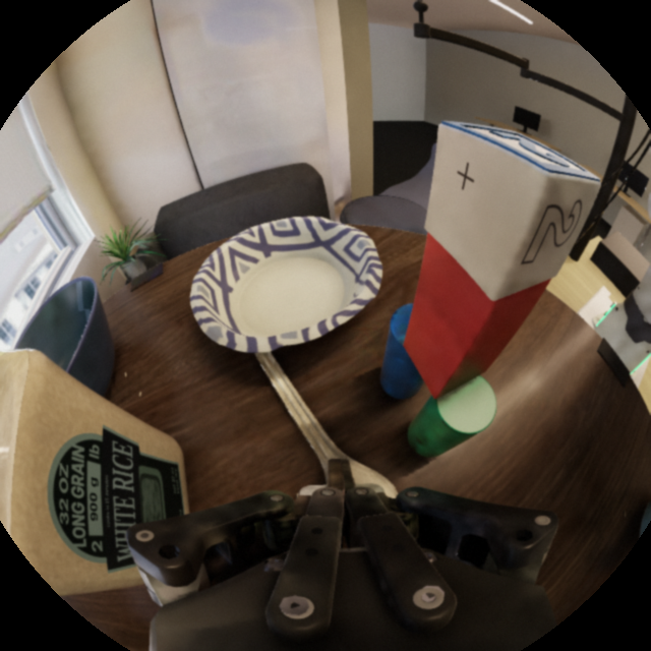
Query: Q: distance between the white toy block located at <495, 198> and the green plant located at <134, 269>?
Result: 111 cm
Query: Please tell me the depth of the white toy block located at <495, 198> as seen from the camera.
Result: 4 cm
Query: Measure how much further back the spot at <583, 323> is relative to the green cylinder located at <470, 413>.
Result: 8 cm
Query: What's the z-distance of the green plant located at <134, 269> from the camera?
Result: 81 cm
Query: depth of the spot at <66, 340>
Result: 20 cm
